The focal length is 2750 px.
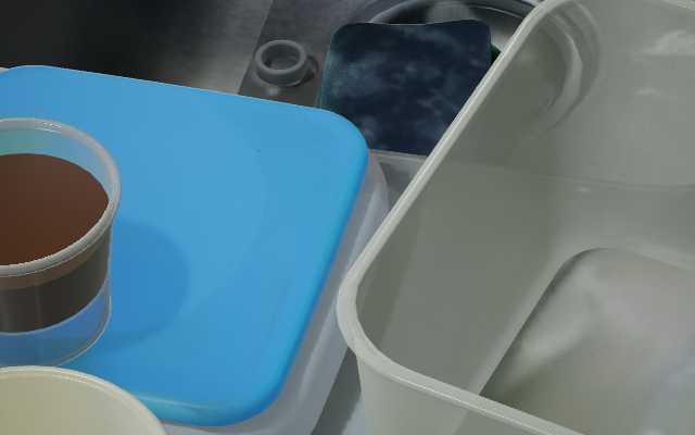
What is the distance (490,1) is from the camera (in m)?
1.185

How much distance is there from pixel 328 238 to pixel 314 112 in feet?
0.192

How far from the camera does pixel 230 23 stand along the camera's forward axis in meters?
1.168

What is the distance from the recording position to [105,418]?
2.403 feet

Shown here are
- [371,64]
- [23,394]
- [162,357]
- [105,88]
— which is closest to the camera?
[23,394]

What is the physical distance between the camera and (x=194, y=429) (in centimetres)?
81.2

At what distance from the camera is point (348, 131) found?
0.887 m

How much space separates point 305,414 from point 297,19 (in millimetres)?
375

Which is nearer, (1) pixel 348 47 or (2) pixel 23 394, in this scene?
(2) pixel 23 394

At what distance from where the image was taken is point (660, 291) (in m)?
0.876

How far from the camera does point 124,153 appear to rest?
88.3 cm

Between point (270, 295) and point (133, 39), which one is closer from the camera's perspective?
point (270, 295)

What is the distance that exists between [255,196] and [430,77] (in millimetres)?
254

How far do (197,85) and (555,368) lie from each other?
32.8 cm

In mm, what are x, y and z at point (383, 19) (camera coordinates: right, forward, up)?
(16, 1179, 85)

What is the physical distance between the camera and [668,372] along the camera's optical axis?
0.851 metres

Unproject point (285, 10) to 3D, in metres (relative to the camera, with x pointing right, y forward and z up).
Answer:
(-0.027, 1.175, 0.088)

